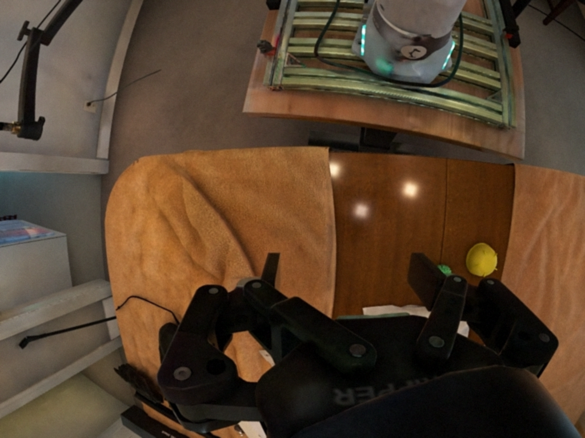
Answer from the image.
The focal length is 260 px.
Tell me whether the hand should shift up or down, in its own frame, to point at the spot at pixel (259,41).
up
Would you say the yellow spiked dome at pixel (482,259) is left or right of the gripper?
right
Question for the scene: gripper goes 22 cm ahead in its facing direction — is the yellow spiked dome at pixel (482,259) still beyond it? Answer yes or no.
no
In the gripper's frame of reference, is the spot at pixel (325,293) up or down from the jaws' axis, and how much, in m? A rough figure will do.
down: 0.18 m
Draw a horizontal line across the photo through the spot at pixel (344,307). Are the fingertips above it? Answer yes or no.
yes
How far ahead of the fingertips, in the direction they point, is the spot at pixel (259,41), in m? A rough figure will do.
0.31 m
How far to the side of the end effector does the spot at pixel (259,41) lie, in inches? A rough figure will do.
left: 4 in
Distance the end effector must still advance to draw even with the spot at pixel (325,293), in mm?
239 mm
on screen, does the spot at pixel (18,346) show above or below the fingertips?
below
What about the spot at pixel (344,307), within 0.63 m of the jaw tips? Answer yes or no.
yes
